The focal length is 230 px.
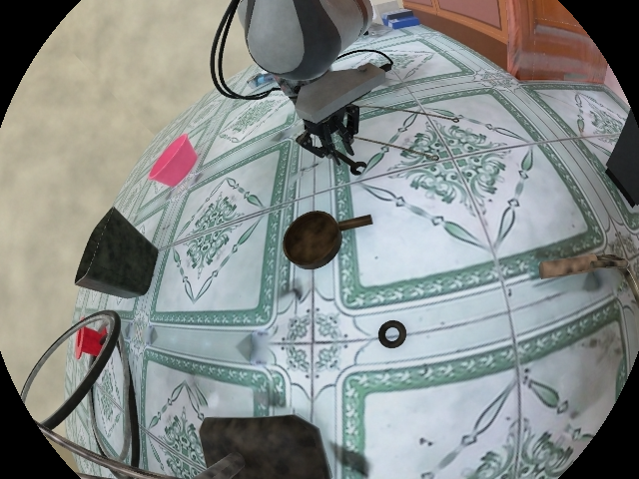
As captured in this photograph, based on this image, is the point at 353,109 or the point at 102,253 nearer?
the point at 353,109

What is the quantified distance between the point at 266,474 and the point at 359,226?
1.394 feet

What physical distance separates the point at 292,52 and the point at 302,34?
20 mm

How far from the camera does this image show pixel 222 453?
0.233 metres

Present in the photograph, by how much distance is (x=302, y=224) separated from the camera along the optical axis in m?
0.456

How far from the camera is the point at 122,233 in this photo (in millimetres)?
539

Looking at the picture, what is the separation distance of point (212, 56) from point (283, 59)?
0.265 ft

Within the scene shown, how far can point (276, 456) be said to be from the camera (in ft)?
0.696

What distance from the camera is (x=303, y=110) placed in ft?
0.888

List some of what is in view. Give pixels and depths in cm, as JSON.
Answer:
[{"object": "dark ring", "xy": [400, 341], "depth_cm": 27.9}, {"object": "black basket", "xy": [124, 247], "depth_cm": 54.1}, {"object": "round rusty brown container", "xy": [319, 234], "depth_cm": 42.8}, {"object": "blue box", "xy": [404, 16], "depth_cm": 86.5}, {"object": "pink bucket", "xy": [180, 166], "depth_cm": 84.4}]

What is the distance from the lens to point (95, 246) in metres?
0.633

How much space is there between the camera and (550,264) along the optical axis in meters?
0.208

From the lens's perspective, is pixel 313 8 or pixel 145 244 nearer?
pixel 313 8

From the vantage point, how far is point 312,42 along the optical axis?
0.149 meters

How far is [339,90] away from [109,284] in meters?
0.783

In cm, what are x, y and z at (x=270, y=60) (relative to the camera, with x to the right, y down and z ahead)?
(-4.6, -16.7, 16.9)

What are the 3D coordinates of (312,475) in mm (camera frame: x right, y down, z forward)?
(-10, 306, 191)

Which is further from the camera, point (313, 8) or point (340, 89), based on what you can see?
point (340, 89)
